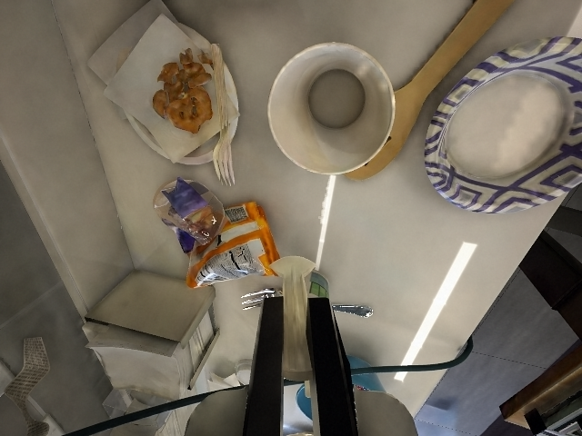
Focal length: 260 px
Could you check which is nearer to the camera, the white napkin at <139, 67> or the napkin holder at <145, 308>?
The white napkin is nearer the lens.

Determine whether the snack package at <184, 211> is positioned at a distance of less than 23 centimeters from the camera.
no

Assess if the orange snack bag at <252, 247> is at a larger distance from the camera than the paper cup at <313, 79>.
yes

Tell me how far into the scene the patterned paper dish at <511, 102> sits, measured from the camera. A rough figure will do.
The patterned paper dish at <511, 102> sits about 25 centimeters away.

